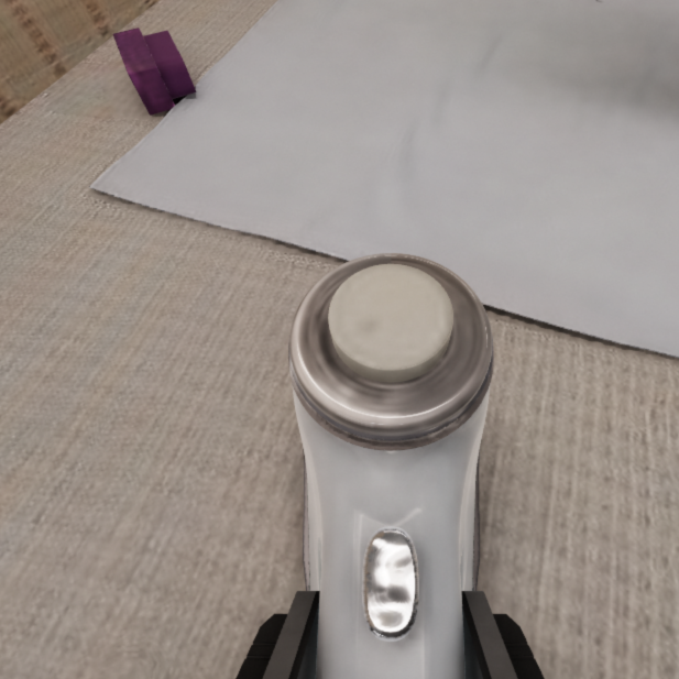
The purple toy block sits 36.9 cm from the gripper's fingertips.
